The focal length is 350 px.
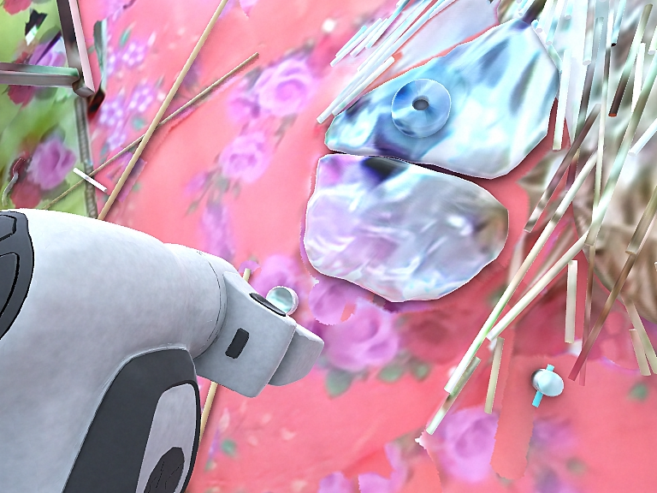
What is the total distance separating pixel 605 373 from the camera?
41.1cm

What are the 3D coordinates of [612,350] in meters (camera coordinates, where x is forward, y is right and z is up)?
(0.414, 0.338, -0.123)

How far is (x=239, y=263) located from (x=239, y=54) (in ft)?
1.212

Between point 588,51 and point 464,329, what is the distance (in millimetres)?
376

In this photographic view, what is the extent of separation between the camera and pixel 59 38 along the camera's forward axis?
708 millimetres

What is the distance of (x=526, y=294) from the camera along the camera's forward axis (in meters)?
0.432

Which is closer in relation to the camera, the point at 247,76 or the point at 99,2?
the point at 247,76

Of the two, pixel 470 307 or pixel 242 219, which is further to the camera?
pixel 242 219

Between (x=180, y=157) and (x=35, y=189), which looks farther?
(x=35, y=189)

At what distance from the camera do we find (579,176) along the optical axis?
0.429 metres

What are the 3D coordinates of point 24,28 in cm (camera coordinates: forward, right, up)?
(73.5, -64.2, 46.0)

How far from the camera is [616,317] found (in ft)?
1.376

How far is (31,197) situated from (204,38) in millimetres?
430

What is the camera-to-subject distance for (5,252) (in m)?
0.132

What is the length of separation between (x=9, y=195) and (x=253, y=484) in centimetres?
67.5

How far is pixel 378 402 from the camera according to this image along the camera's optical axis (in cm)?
45.5

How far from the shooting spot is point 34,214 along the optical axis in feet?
0.490
